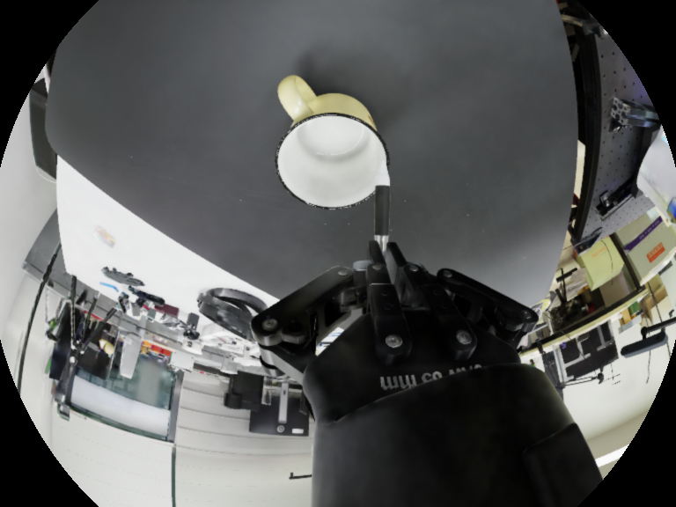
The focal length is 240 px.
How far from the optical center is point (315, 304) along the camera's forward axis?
9.9 centimetres

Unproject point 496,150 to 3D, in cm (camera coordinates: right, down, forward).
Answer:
(20.9, -13.5, 24.8)

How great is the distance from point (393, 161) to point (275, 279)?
35.0 cm

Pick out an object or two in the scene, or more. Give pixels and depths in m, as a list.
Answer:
- yellow mug (322, 135): 0.243 m
- black coiled band (211, 312): 0.563 m

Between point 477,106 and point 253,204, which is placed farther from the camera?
point 253,204

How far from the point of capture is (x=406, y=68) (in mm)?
183

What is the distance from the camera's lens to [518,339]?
0.271 ft

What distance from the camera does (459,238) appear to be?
1.283 feet

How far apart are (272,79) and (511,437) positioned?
0.284m

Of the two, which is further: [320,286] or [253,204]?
[253,204]

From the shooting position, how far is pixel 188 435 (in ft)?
3.734

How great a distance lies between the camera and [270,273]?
48.5 centimetres

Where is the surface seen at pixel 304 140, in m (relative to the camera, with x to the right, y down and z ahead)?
(-0.038, -0.126, 0.245)

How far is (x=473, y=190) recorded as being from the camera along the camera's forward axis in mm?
305

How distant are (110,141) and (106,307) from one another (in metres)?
1.343

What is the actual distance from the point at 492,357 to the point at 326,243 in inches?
13.79

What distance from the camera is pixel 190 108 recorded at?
20.6 centimetres

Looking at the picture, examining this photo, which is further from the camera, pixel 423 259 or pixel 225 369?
pixel 225 369
